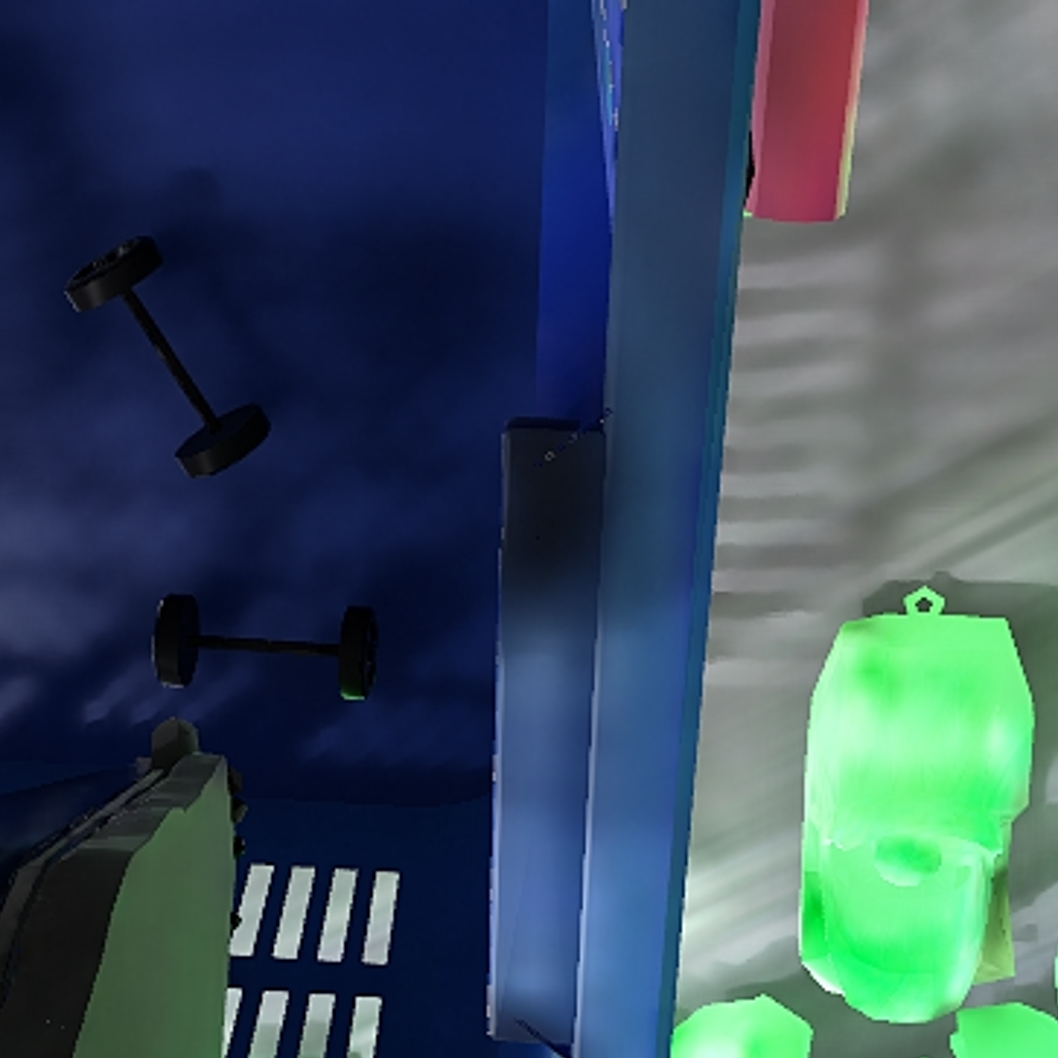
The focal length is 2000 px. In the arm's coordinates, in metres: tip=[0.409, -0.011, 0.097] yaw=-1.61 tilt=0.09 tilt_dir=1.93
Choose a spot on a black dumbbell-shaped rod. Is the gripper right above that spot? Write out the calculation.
Black dumbbell-shaped rod: pixel (234, 426)
Where the gripper would land: (734, 94)
Gap right in the picture: about -0.060 m
Gap up in the picture: about -0.039 m
Picture right, in the arm's axes = (cos(yaw), sin(yaw)) = (cos(-1.61), sin(-1.61)) = (-0.039, -0.999)
Picture up, in the arm's axes = (-sin(yaw), cos(yaw)) = (0.999, -0.039)
Move = gap right * picture right + gap up * picture up = -0.060 * (-0.039, -0.999) + (-0.039) * (0.999, -0.039) = (-0.037, 0.061) m
Goal = tip + move = (0.409, -0.011) + (-0.037, 0.061) = (0.372, 0.050) m
Distance to move = sqrt((-0.037)^2 + 0.061^2) = 0.071 m
Lined up (within 0.02 m)? 0.071 >= 0.02, so no
